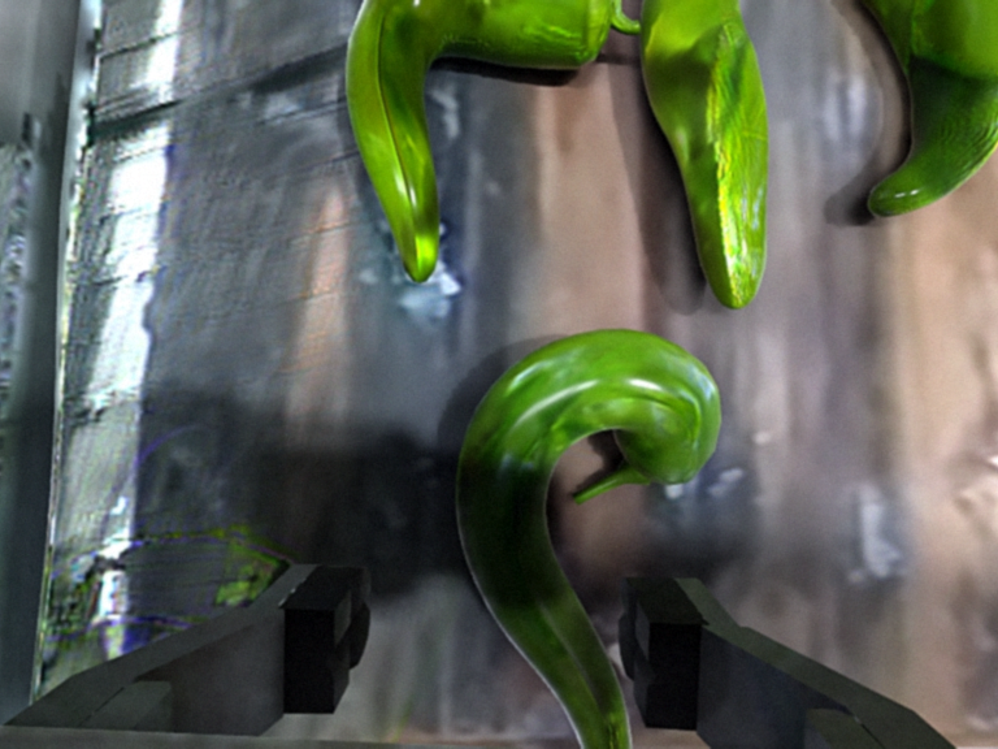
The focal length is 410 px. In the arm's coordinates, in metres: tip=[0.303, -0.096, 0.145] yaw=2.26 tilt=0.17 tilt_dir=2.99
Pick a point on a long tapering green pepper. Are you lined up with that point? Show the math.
Long tapering green pepper: pixel (704, 38)
Where the gripper would land: (480, 527)
Gap right in the image ≈ 0.075 m
Gap up in the image ≈ 0.176 m
Image right, in the arm's axes = (cos(yaw), sin(yaw)) = (cos(2.26), sin(2.26)) = (-0.636, 0.772)
Image up, in the arm's axes = (-sin(yaw), cos(yaw)) = (-0.772, -0.636)
Move = gap right × image right + gap up × image up = 0.075 × (-0.636, 0.772) + 0.176 × (-0.772, -0.636) = (-0.184, -0.054) m
New position = tip + move = (0.303, -0.096) + (-0.184, -0.054) = (0.119, -0.150) m
Distance to move = √((-0.184)² + (-0.054)²) = 0.192 m
Lined up (within 0.02 m)? 0.192 ≥ 0.02, so no
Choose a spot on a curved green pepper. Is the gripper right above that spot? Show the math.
Curved green pepper: pixel (556, 34)
Where the gripper would land: (480, 527)
Gap right in the image ≈ 0.023 m
Gap up in the image ≈ 0.182 m
Image right, in the arm's axes = (cos(yaw), sin(yaw)) = (cos(2.26), sin(2.26)) = (-0.636, 0.772)
Image up, in the arm's axes = (-sin(yaw), cos(yaw)) = (-0.772, -0.636)
Move = gap right × image right + gap up × image up = 0.023 × (-0.636, 0.772) + 0.182 × (-0.772, -0.636) = (-0.155, -0.098) m
New position = tip + move = (0.303, -0.096) + (-0.155, -0.098) = (0.148, -0.194) m
Distance to move = √((-0.155)² + (-0.098)²) = 0.183 m
Lined up (within 0.02 m)? 0.183 ≥ 0.02, so no
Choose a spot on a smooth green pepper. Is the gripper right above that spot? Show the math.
Smooth green pepper: pixel (942, 50)
Where the gripper would land: (480, 527)
Gap right in the image ≈ 0.189 m
Gap up in the image ≈ 0.196 m
Image right, in the arm's axes = (cos(yaw), sin(yaw)) = (cos(2.26), sin(2.26)) = (-0.636, 0.772)
Image up, in the arm's axes = (-sin(yaw), cos(yaw)) = (-0.772, -0.636)
Move = gap right × image right + gap up × image up = 0.189 × (-0.636, 0.772) + 0.196 × (-0.772, -0.636) = (-0.272, 0.021) m
New position = tip + move = (0.303, -0.096) + (-0.272, 0.021) = (0.031, -0.075) m
Distance to move = √((-0.272)² + 0.021²) = 0.273 m
Lined up (within 0.02 m)? 0.273 ≥ 0.02, so no
